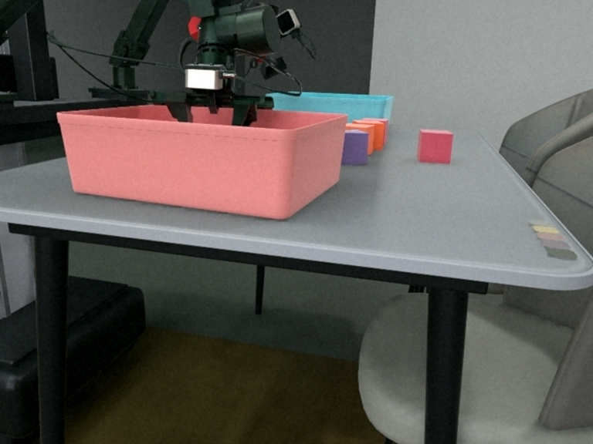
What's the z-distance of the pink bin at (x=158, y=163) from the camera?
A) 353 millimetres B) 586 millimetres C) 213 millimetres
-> B
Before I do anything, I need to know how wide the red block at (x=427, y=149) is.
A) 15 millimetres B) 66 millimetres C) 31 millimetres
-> B
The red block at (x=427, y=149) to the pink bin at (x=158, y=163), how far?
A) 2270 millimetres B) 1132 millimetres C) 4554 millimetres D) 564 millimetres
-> D
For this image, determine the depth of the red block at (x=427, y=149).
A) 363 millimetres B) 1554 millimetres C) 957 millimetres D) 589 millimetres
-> C
